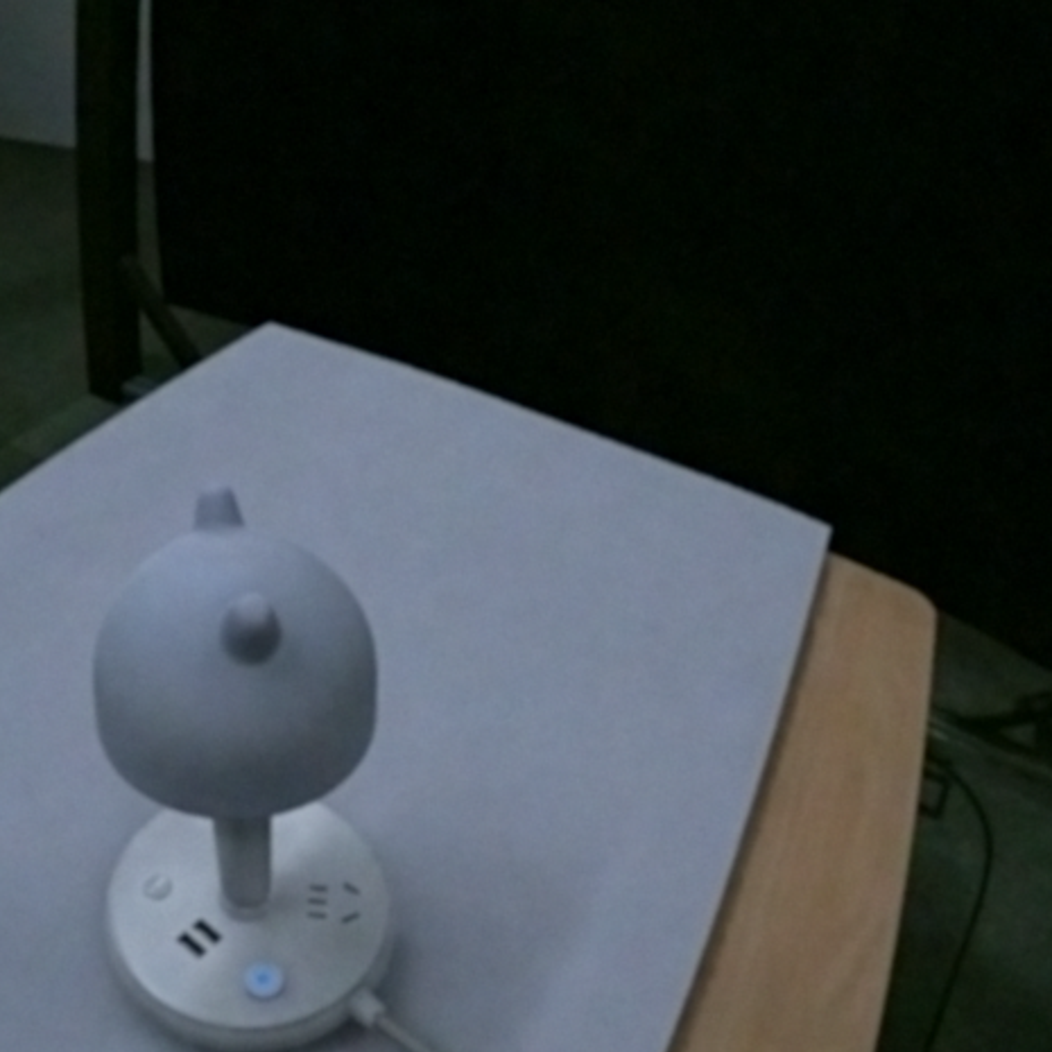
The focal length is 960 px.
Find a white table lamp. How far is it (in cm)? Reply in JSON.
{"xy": [256, 627], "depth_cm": 23.2}
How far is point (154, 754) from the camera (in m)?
0.25
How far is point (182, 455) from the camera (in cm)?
62.9
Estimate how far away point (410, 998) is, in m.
0.38
